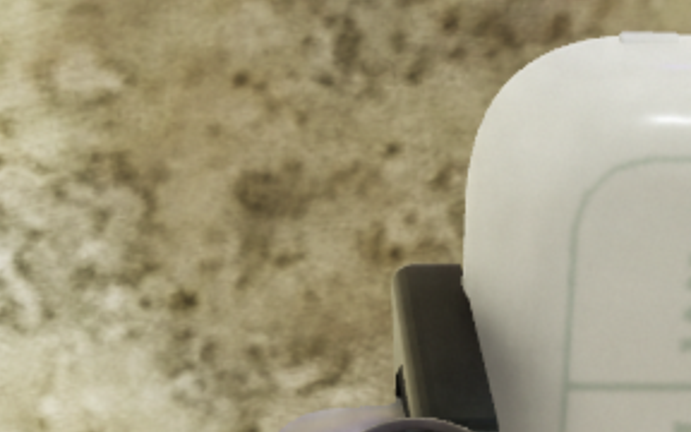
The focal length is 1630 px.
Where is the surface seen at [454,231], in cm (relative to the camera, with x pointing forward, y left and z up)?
(34.0, -2.3, -0.3)

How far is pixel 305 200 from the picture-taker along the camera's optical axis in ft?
1.105

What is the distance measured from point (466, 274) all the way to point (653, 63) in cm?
2.7

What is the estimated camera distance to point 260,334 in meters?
0.347

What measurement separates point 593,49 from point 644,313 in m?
0.024

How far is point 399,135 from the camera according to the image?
33.2 centimetres

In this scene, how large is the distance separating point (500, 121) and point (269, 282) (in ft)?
0.651

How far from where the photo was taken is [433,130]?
0.332 meters

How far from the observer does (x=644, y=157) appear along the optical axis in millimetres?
142

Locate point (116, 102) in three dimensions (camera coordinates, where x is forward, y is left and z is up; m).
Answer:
(0.329, 0.046, 0.023)

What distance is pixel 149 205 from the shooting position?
13.25 inches

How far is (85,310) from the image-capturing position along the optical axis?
34.4 centimetres

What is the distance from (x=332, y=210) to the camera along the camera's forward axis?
13.29 inches

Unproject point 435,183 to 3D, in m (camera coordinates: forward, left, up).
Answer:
(0.336, -0.019, 0.007)

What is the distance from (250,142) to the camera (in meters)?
0.332
